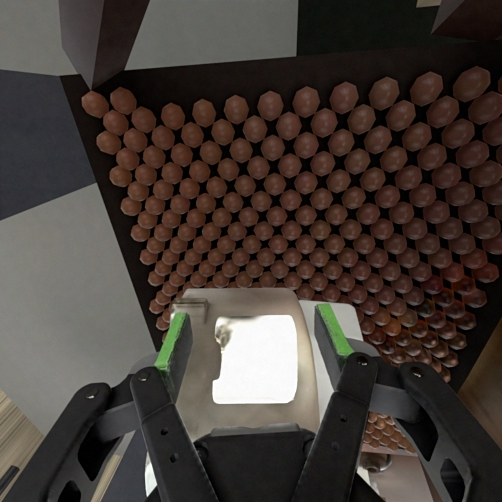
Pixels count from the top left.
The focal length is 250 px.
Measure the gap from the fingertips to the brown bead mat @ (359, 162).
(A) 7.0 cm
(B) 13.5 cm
(B)
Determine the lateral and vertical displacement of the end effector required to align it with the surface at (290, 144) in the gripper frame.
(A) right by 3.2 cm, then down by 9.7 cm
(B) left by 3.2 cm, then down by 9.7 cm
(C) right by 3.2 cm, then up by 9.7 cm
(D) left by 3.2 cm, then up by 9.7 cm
(C)
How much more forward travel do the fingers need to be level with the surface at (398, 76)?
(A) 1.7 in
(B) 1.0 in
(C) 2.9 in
(C)
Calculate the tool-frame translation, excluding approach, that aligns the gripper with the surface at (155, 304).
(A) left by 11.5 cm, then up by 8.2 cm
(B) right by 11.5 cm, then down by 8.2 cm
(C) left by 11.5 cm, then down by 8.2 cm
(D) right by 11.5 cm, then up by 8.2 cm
(C)
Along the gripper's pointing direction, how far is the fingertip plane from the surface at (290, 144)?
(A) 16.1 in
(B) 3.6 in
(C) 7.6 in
(B)
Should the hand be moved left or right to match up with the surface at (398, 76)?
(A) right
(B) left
(A)
